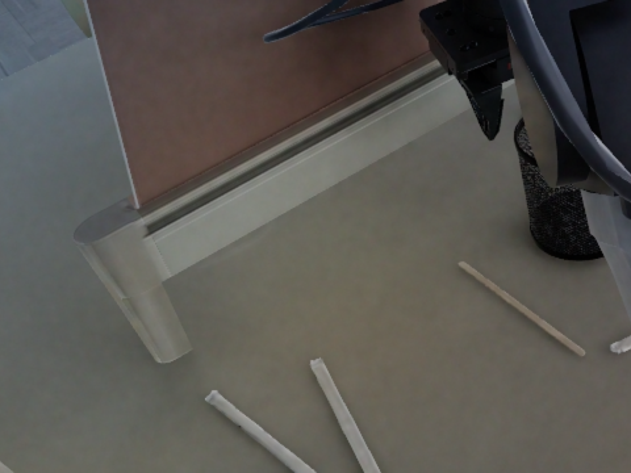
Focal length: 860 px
Is the wooden stirrer near (581, 354) more remote from the camera than the spot at (379, 302)? True or false? -> False
What's the 3D distance the wooden stirrer near (581, 354) to the wrapped stirrer near (226, 407) (meters)? Reply in plain English. -> Estimated: 0.263 m.
Distance, the spot at (590, 327) to the spot at (379, 302) (meters)? Reply in plain English. -> Around 0.168 m, point to point.
distance from camera to the wrapped stirrer near (226, 407) (meters)? Reply in plain English. -> The wrapped stirrer near (226, 407) sits about 0.649 m away.
Which one is more distant from the lens: the spot at (452, 237) or the spot at (588, 120)? Reply in plain English. -> It would be the spot at (452, 237).
Give me the depth of the spot at (381, 386). Give it in meters. Reply in plain English. -> Close to 0.629 m.
